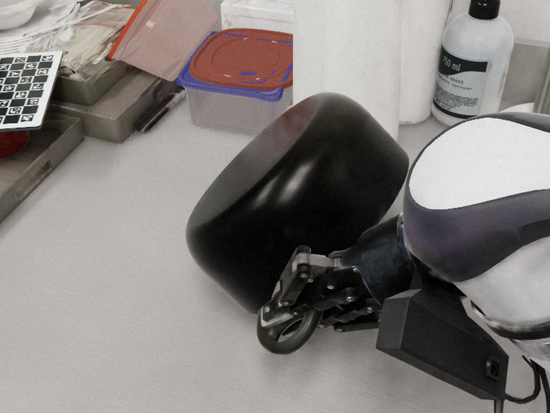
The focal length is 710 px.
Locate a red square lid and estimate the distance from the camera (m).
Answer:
(263,56), 1.071 m

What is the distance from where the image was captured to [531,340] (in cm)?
41.1

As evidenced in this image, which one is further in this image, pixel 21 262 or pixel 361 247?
pixel 21 262

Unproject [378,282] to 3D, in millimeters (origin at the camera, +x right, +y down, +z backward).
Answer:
(79, 58, -546)

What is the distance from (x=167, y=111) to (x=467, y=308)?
0.558 meters

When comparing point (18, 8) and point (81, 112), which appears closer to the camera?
point (81, 112)

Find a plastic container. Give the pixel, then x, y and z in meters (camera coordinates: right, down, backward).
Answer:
[183, 23], at (-0.133, -0.267, -1.033)

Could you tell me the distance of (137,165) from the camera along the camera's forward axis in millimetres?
1011

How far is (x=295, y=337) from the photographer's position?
1.996 feet

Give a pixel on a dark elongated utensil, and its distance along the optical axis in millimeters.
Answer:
(161,110), 1098 millimeters

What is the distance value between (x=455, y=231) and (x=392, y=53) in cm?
61.1

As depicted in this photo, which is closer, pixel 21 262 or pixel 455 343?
pixel 455 343

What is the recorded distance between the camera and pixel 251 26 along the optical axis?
3.749 ft

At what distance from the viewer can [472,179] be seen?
1.196 ft

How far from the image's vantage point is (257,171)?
692mm

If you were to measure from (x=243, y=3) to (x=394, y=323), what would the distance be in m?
0.783

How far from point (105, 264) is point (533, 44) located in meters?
0.691

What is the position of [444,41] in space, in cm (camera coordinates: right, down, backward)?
(24.0, -23.4, -101.7)

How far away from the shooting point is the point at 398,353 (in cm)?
47.7

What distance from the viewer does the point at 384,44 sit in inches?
35.85
